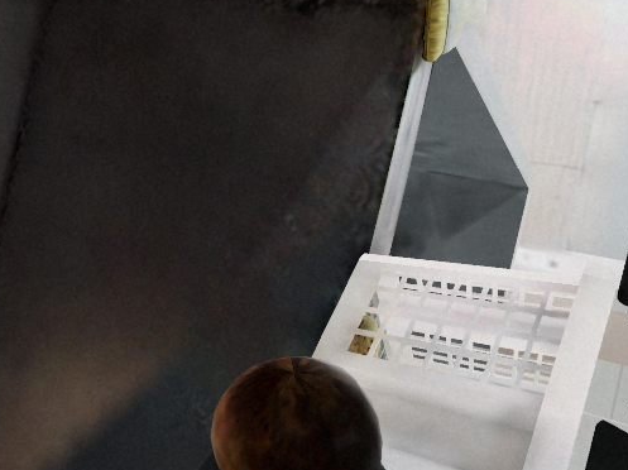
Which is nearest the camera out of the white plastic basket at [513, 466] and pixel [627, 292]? pixel [627, 292]
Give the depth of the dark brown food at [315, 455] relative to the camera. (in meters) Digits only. 0.081
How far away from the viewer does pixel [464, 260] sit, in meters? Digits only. 1.453
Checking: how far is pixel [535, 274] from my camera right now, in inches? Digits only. 15.8
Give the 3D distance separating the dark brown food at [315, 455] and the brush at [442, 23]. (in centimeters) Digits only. 42.8
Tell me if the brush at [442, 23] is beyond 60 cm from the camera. No.
